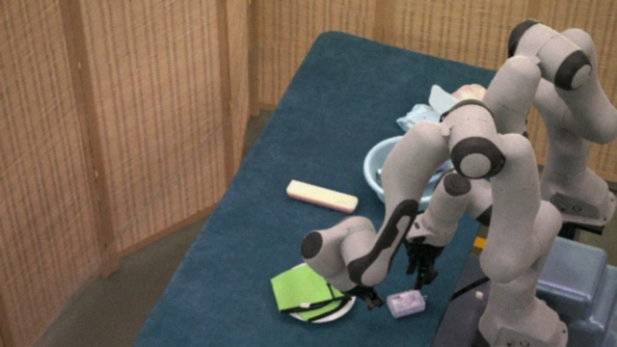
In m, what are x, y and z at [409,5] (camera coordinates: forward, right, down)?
(4.627, 0.337, -0.563)

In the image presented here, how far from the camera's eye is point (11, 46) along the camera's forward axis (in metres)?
3.705

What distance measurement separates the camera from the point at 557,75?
325.7 cm

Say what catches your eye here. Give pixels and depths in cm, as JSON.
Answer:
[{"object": "clear purple box", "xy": [407, 301], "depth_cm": 355.4}, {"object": "white plate", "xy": [350, 304], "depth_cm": 355.4}]

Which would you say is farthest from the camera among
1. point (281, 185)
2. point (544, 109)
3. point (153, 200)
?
point (153, 200)

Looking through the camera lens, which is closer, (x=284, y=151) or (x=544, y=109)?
(x=544, y=109)

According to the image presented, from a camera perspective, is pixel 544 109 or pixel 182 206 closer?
pixel 544 109

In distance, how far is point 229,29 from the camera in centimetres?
439.4

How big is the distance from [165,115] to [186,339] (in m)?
1.083

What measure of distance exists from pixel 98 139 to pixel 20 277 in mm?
482

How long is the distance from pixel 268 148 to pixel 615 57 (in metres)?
1.303

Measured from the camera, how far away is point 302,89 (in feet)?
13.666

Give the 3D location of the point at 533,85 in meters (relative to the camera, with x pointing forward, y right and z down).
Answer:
(3.254, 0.530, -0.208)

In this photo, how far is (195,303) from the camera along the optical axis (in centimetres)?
358.0

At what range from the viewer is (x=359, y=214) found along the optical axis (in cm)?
380.3

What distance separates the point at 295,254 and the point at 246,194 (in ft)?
0.867

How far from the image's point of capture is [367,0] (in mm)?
4662

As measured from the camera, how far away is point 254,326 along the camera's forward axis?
3.528 metres
